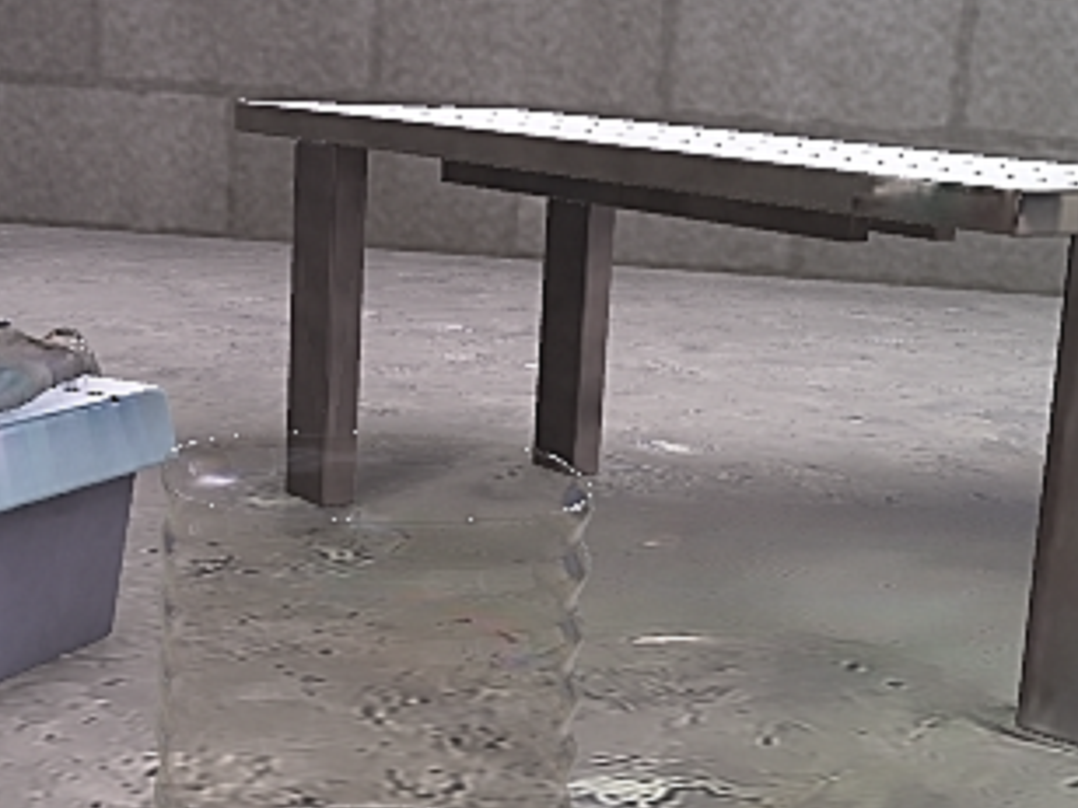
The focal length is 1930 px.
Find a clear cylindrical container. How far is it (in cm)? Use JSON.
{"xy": [288, 711], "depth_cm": 61.7}
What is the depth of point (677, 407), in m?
1.675
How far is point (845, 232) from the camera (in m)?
1.033
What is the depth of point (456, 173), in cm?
129.3
